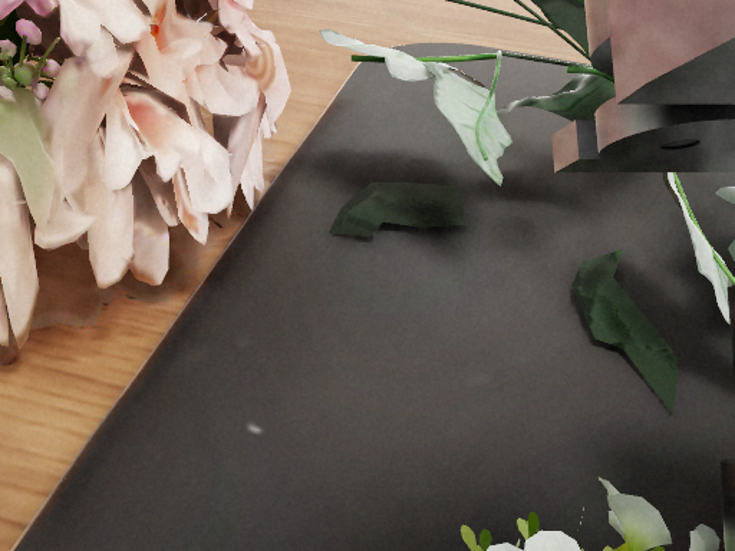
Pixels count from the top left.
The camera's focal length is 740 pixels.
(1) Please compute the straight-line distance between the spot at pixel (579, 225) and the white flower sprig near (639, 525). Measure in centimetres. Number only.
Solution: 16.1
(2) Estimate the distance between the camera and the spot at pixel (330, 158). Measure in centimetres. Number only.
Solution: 27.1
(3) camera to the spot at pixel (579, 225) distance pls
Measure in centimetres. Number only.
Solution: 24.9
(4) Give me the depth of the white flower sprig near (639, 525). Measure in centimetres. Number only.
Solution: 10.1
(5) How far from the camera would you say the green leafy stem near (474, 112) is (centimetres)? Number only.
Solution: 22.3
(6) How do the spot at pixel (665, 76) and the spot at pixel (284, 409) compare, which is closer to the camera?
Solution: spot at pixel (665, 76)
